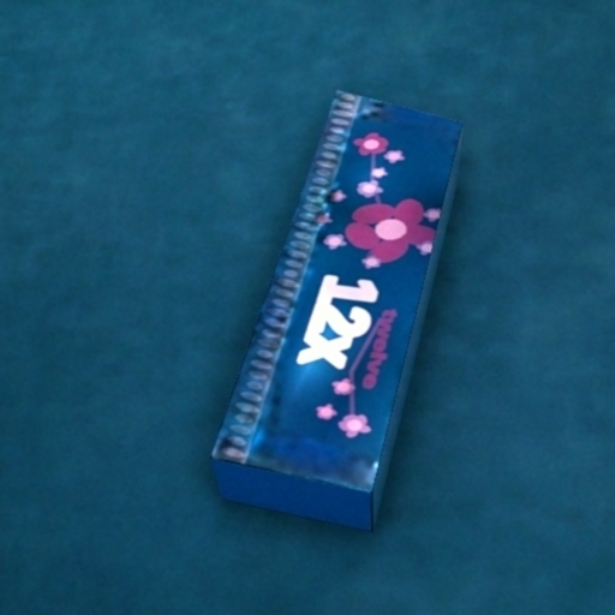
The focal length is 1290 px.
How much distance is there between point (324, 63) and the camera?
21.80 inches

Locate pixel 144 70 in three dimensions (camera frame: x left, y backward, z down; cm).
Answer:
(7.0, -55.7, -10.3)

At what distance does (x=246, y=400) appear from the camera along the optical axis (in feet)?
1.404

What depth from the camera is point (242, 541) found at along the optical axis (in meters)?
0.440

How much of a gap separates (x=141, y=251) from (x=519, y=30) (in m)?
0.193

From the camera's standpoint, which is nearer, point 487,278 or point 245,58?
point 487,278

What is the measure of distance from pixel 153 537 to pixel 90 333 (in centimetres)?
8.7

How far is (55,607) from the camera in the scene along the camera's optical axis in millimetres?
430

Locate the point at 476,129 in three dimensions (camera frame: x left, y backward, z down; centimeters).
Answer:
(-7.0, -53.0, -7.3)

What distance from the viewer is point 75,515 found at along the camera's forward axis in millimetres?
448

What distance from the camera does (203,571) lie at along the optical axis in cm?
43.5

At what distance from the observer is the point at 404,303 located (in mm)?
445

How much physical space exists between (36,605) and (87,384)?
8.4 centimetres

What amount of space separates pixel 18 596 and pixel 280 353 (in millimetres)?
120

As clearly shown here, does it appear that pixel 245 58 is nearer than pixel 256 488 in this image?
No

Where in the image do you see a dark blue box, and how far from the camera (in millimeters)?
(353, 368), 433 millimeters

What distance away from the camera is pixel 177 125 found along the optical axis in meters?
0.539

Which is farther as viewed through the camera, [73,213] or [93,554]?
[73,213]
